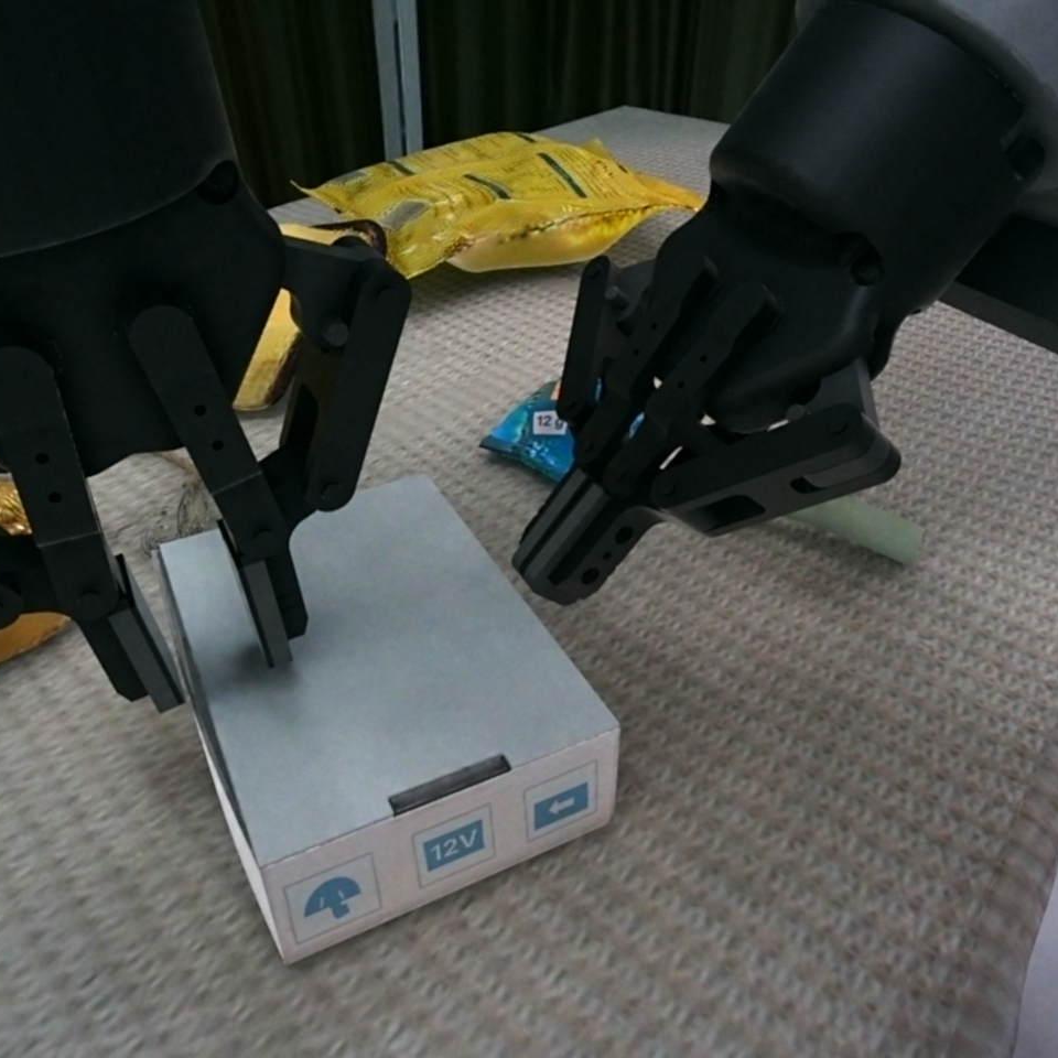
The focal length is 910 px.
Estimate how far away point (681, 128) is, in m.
0.860
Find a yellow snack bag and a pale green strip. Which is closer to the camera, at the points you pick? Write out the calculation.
Yellow snack bag: pixel (452, 206), depth ≈ 52.4 cm
Pale green strip: pixel (846, 514), depth ≈ 34.7 cm
Comparison: 34.7 < 52.4
Answer: pale green strip
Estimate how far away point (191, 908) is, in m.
0.235
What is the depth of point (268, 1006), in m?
0.215
